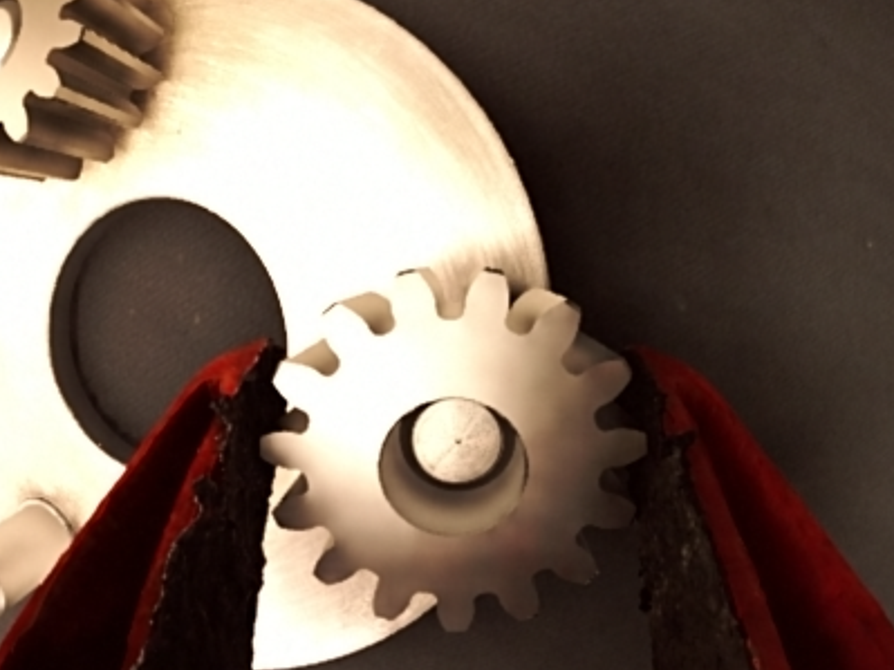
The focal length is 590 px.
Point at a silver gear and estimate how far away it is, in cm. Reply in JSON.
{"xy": [346, 368], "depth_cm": 5.9}
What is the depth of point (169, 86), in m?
0.090
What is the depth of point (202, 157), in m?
0.091
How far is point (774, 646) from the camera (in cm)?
3.3
